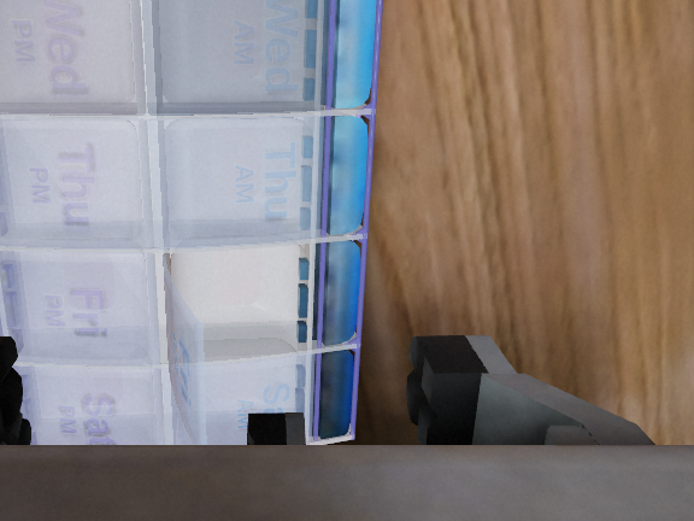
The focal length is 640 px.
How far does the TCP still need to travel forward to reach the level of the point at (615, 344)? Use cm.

Roughly 7.1 cm.

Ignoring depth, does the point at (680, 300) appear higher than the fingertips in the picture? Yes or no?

Yes.

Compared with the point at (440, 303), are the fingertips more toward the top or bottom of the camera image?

The fingertips are closer to the bottom edge than the point at (440, 303).

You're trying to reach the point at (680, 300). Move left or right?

Hmm, right.

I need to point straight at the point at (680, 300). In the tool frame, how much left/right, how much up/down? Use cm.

Go 14.4 cm right and 1.9 cm down.

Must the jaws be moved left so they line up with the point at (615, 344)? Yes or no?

No.

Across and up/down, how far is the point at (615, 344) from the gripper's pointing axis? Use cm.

It's 12.5 cm right and 3.3 cm down.

